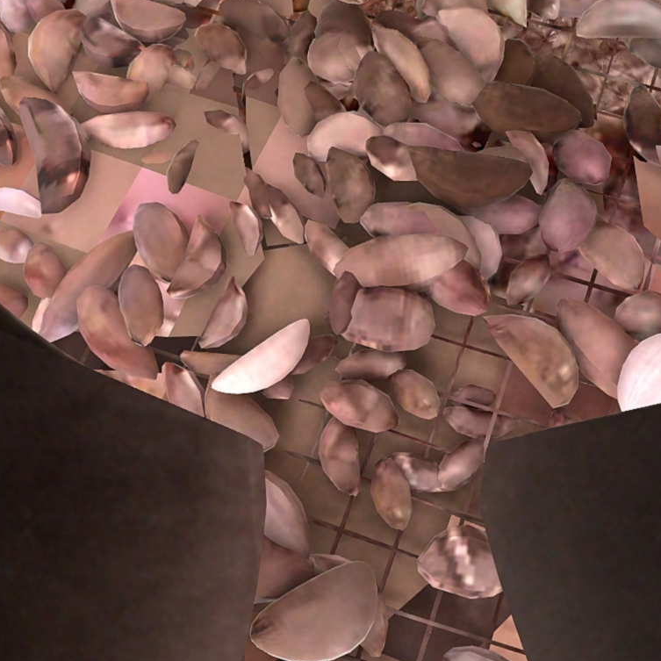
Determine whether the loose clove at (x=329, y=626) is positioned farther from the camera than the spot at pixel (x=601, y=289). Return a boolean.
False
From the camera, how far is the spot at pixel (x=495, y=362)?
The z-distance from the camera to the spot at pixel (x=495, y=362) is 0.156 meters.
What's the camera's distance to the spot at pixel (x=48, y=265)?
The z-distance from the camera to the spot at pixel (x=48, y=265) is 0.149 meters.
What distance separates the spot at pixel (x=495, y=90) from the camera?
The camera's distance to the spot at pixel (x=495, y=90) comes out to 0.154 meters.
